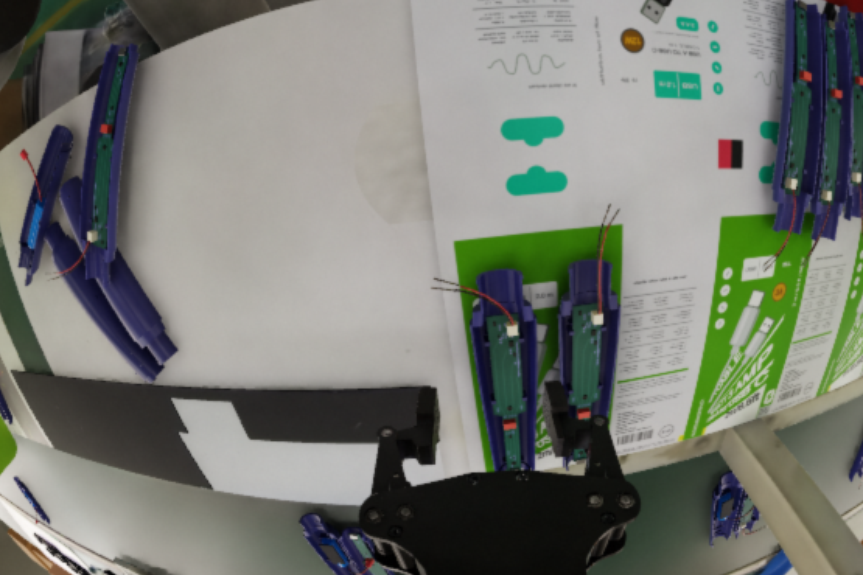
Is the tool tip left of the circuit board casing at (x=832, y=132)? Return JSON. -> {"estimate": true}
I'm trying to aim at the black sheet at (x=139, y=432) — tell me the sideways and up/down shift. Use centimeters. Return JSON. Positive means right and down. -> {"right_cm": -35.2, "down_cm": 13.1}
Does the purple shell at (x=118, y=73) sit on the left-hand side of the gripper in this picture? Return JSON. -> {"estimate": true}
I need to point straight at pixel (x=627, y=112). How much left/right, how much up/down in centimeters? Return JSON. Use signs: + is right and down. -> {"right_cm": 8.1, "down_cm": -12.8}
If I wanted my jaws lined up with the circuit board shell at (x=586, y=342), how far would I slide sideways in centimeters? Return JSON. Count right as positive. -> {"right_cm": 6.4}
